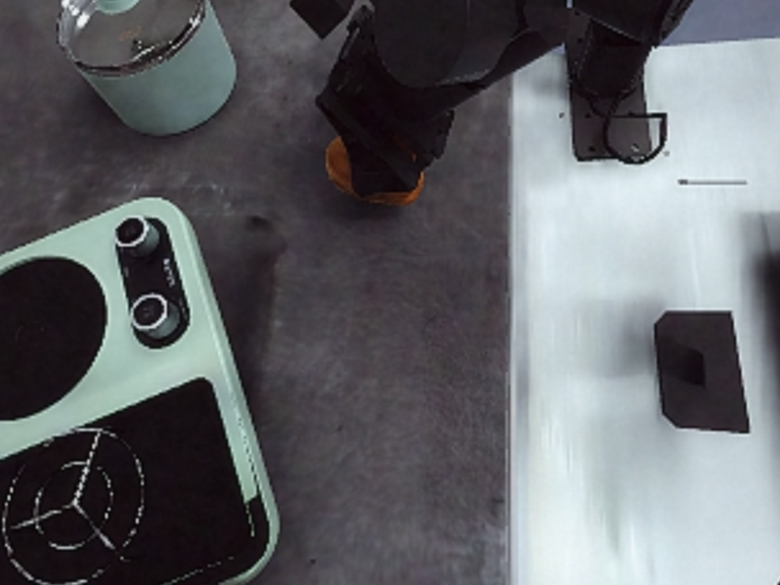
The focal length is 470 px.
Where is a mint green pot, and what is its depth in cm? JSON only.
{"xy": [186, 85], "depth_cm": 49.8}
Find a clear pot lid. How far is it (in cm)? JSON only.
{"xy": [124, 16], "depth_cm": 46.0}
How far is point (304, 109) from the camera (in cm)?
53.5
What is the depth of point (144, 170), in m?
0.538
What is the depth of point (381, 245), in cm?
46.9
